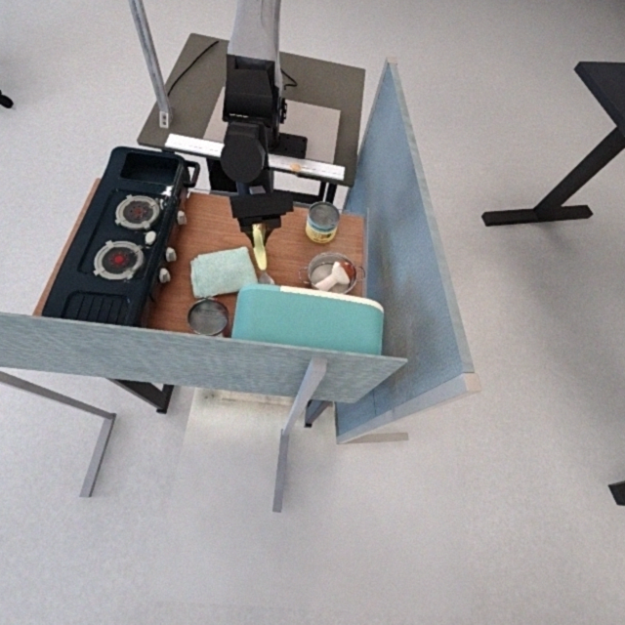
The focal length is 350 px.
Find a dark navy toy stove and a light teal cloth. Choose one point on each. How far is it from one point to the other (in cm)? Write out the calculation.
Dark navy toy stove: at (140, 220), depth ≈ 66.6 cm
Light teal cloth: at (213, 278), depth ≈ 67.1 cm
Offset across the image ≈ 18.0 cm
Depth offset = 67.1 - 66.6 = 0.5 cm
Straight-line distance = sqrt(offset across the image^2 + depth offset^2) = sqrt(18.0^2 + 0.5^2) = 18.0 cm
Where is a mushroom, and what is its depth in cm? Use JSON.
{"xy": [341, 275], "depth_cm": 67.4}
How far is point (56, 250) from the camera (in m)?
1.451
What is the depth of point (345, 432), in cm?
113.2
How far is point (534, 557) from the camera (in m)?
1.189
